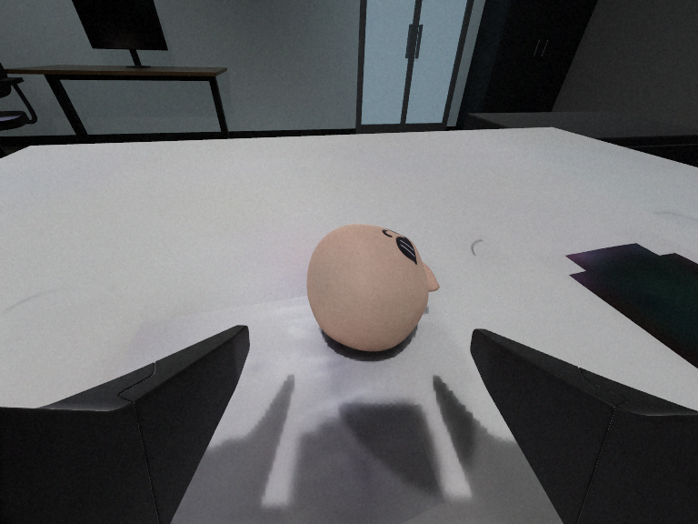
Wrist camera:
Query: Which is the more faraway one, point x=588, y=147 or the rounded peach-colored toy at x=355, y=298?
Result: Point x=588, y=147.
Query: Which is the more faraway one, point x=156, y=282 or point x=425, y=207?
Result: Point x=425, y=207.
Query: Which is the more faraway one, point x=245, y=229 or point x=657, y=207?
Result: Point x=657, y=207.
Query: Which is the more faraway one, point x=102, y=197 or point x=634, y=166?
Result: Point x=634, y=166.
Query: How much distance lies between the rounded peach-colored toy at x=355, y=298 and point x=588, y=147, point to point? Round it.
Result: 31 in.
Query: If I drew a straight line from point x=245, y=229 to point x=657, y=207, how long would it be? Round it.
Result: 22 in.
